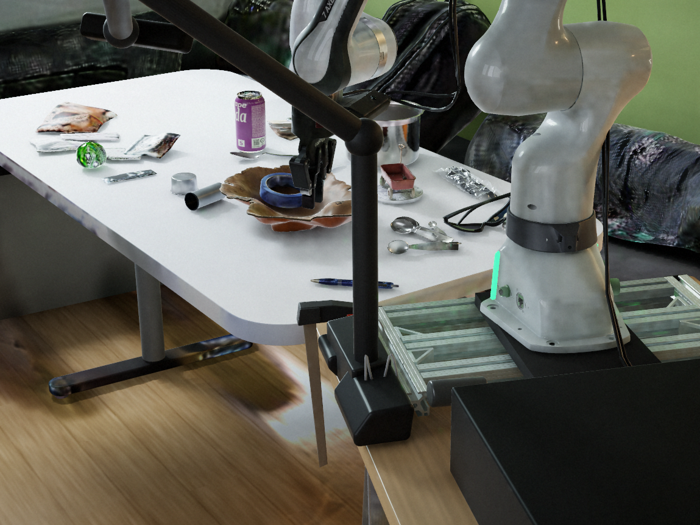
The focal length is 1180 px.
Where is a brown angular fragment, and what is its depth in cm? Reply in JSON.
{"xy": [60, 119], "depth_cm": 272.0}
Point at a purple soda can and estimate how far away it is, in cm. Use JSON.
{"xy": [244, 100], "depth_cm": 249.8}
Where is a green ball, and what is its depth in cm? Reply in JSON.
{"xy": [95, 153], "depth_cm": 243.6}
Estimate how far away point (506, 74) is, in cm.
145.0
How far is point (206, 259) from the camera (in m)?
2.002
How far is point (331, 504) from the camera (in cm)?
262.0
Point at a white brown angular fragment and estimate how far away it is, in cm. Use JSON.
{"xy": [149, 149], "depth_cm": 252.3}
